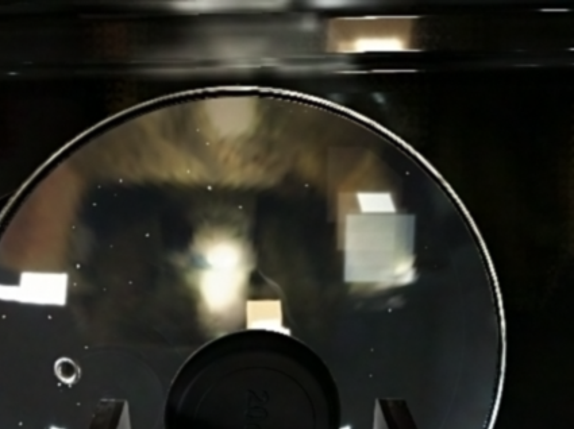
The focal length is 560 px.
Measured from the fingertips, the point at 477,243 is 4.2 inches away.
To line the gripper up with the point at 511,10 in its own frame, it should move 3.8 inches to the right and 4.4 inches up.
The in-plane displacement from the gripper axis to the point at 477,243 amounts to 3.3 inches to the right and 1.2 inches up.
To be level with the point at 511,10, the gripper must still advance 3.9 inches.
